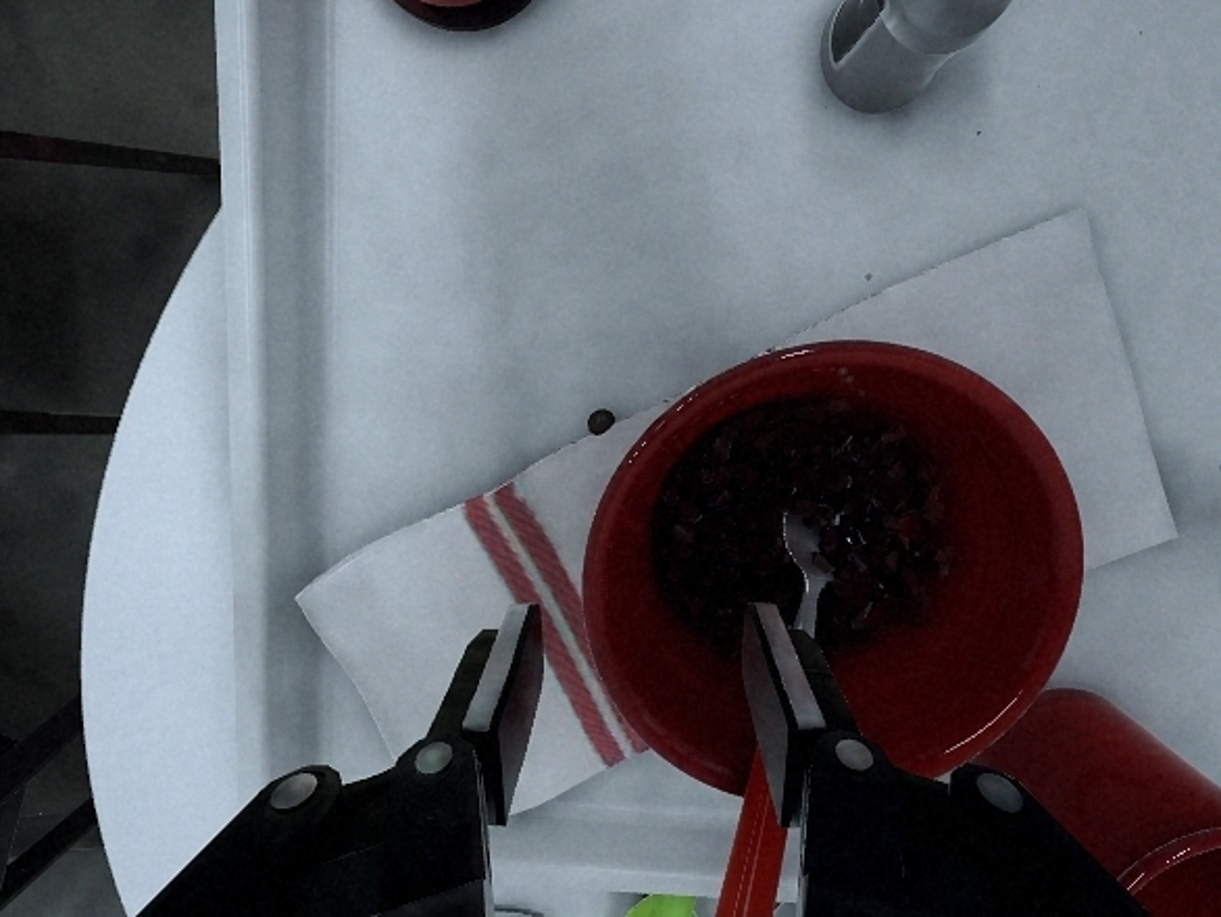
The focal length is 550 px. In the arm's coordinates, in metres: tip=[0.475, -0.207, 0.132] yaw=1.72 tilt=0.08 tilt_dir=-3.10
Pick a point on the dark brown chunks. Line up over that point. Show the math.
Dark brown chunks: pixel (863, 557)
Where the gripper would land: (641, 518)
Error right in the image ≈ 0.086 m
Error up in the image ≈ -0.020 m
Image right, in the arm's axes = (cos(yaw), sin(yaw)) = (cos(1.72), sin(1.72)) = (-0.149, 0.989)
Image up, in the arm's axes = (-sin(yaw), cos(yaw)) = (-0.989, -0.149)
Move = error right × image right + error up × image up = 0.086 × (-0.149, 0.989) + (-0.020) × (-0.989, -0.149) = (0.007, 0.088) m
Target = tip + move = (0.475, -0.207) + (0.007, 0.088) = (0.482, -0.119) m
Distance to move = √(0.007² + 0.088²) = 0.088 m
Lined up before moving (within 0.02 m)? 0.088 ≥ 0.02, so no
